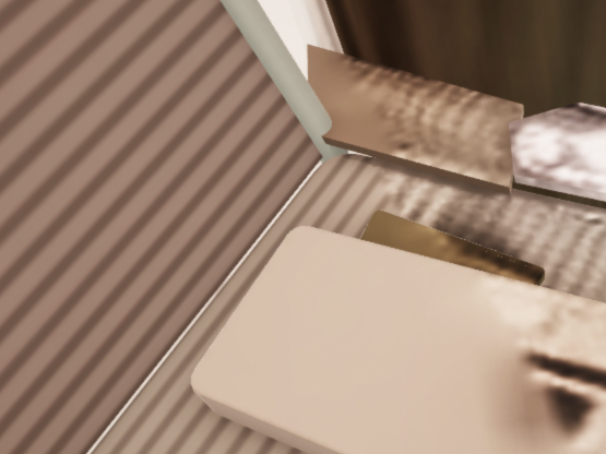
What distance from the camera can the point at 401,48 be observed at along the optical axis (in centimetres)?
48.6

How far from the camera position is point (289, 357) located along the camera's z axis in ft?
1.011

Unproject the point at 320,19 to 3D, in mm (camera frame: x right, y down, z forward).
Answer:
(11, -133, 462)

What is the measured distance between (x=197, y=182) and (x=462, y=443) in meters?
0.173

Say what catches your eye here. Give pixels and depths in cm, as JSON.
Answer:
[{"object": "beige box", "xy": [373, 385], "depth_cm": 28.8}]

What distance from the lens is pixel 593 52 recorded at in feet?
1.518

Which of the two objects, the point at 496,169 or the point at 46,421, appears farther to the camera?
the point at 496,169

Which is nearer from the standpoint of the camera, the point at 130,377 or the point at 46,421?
the point at 46,421

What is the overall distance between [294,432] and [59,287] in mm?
118

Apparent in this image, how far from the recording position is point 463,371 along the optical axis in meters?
0.280

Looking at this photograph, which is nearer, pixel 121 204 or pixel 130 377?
pixel 121 204

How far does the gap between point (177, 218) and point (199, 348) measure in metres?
0.065

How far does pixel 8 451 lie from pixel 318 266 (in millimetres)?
155

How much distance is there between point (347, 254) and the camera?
33.1cm

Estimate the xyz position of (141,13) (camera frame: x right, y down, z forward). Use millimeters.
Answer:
(-70, -92, 314)

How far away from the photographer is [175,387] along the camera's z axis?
34.7 cm

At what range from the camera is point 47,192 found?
30.2 centimetres

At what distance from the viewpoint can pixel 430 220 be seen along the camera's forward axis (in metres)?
0.359
